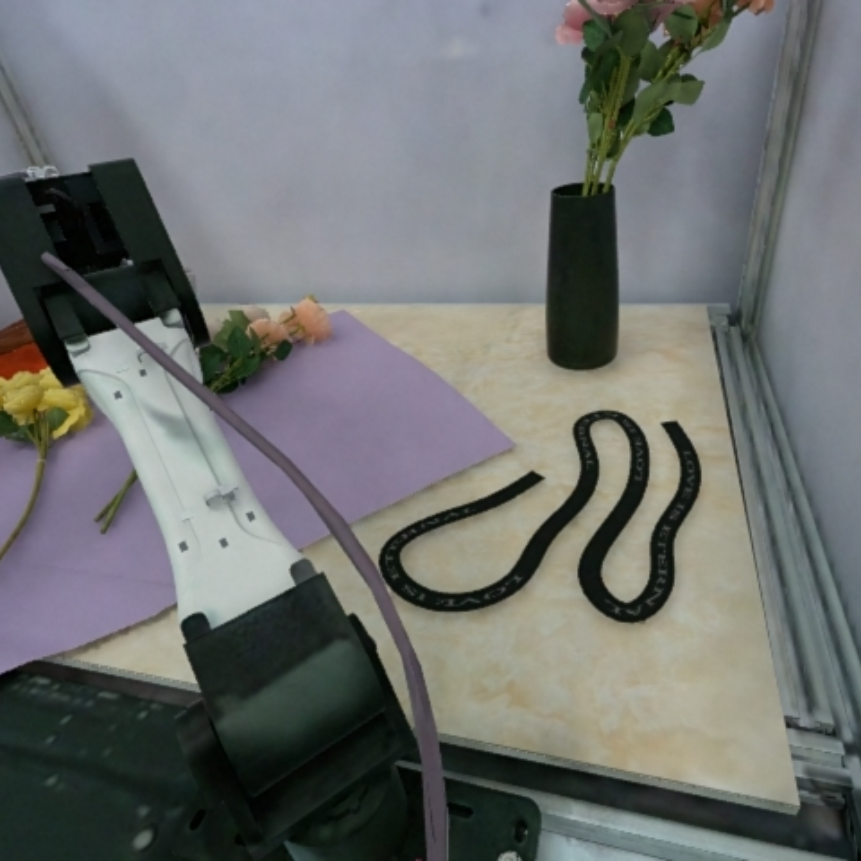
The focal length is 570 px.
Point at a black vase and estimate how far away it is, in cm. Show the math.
Location: (582, 219)
Endpoints: (582, 183), (582, 371)
Apparent size = 371 − 183 = 188 px
Actual size ≈ 22.5 cm
Depth = focal length × actual size ÷ apparent size = 570 × 22.5 ÷ 188 = 68.2 cm
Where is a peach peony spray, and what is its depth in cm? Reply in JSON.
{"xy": [307, 320], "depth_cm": 86.2}
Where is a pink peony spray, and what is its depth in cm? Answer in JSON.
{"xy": [625, 79], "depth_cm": 52.8}
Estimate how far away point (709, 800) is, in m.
0.374
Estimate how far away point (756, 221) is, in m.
0.772
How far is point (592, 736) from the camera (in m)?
0.355
